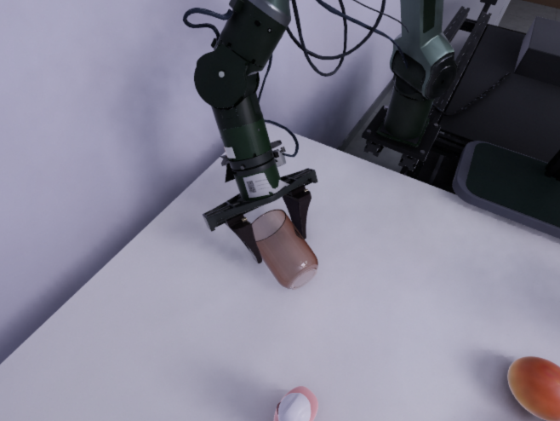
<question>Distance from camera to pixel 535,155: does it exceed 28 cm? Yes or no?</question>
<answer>yes</answer>
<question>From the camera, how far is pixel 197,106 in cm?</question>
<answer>64.3 cm</answer>
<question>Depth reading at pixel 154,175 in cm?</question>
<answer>62.9 cm</answer>
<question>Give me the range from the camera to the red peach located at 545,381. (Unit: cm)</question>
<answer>33.3 cm</answer>
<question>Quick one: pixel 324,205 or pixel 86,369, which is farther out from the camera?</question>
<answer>pixel 324,205</answer>
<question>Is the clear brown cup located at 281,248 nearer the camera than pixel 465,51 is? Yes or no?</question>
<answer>yes</answer>
